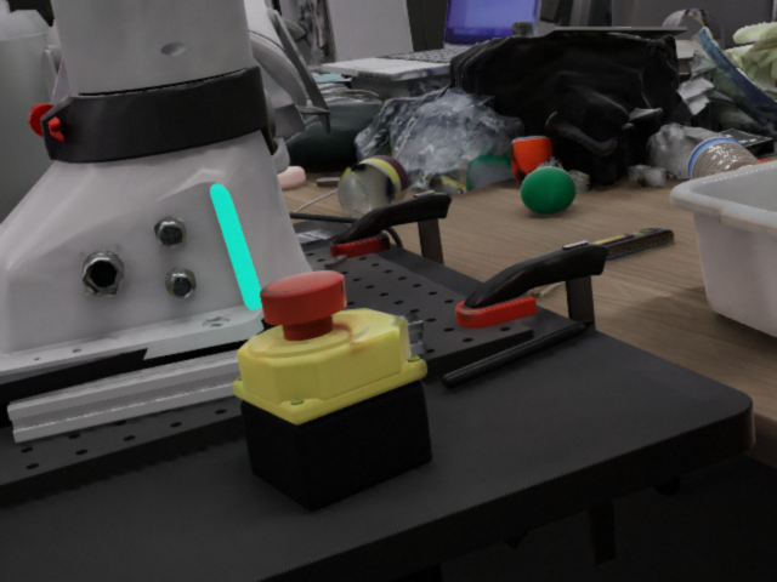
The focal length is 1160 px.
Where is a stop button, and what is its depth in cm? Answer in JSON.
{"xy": [332, 448], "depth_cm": 52.1}
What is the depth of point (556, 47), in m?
1.401
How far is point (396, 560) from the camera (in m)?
0.499
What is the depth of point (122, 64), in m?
0.637
